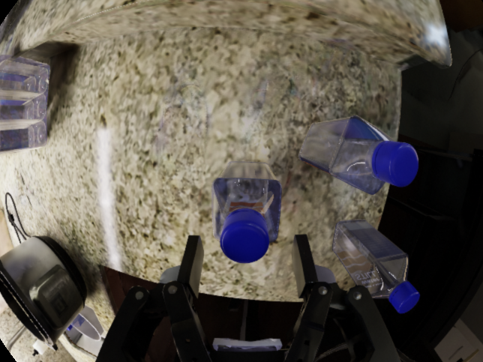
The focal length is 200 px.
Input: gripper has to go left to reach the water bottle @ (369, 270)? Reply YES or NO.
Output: NO
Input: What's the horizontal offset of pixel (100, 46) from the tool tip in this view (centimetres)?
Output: 27.8cm to the left
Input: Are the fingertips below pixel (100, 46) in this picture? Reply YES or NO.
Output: YES
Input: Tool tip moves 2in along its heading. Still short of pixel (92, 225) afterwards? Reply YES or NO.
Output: YES
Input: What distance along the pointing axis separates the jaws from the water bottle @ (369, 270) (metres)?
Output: 0.013m
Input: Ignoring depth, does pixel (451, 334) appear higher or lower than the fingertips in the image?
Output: Lower
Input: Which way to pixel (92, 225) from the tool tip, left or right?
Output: Left
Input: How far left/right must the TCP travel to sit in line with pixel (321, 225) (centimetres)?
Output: 12.0cm to the right
